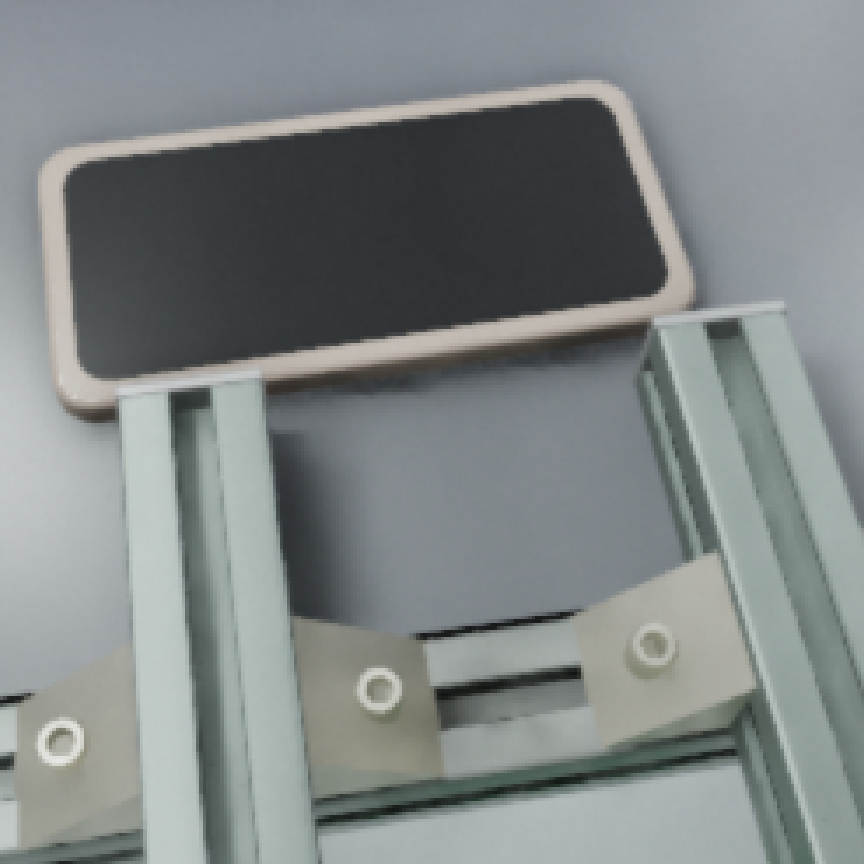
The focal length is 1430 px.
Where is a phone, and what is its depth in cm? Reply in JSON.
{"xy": [571, 197], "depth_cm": 35.0}
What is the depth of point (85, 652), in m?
0.29
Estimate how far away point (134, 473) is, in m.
0.28
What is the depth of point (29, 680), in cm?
28.7
